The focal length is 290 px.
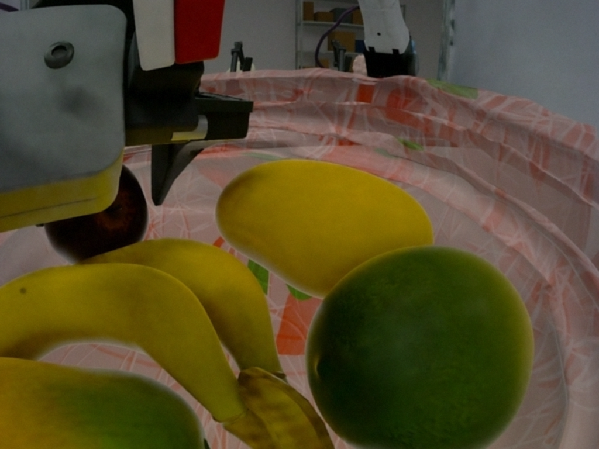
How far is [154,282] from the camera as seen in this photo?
82mm

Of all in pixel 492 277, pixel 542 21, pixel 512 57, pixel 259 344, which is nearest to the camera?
pixel 492 277

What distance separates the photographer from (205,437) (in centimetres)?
6.5

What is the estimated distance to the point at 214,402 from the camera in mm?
71

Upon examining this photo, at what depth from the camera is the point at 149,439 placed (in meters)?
0.043

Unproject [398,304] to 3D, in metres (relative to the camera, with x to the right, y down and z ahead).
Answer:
(0.023, 0.019, 0.063)

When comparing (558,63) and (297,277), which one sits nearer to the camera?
(297,277)

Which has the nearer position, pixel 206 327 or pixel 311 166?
pixel 206 327

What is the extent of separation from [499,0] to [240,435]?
0.853 metres

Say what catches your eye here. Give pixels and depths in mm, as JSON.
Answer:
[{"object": "green mango", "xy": [412, 380], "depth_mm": 52}, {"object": "bananas", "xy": [190, 302], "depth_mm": 82}]

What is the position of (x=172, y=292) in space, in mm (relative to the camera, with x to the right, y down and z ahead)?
(-39, 21, 81)

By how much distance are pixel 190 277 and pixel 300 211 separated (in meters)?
0.054

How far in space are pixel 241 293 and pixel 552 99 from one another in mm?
659

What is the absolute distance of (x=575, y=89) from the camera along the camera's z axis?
313 mm

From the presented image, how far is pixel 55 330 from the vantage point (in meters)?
0.073

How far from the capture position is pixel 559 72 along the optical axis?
0.339 m

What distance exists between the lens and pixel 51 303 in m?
0.073
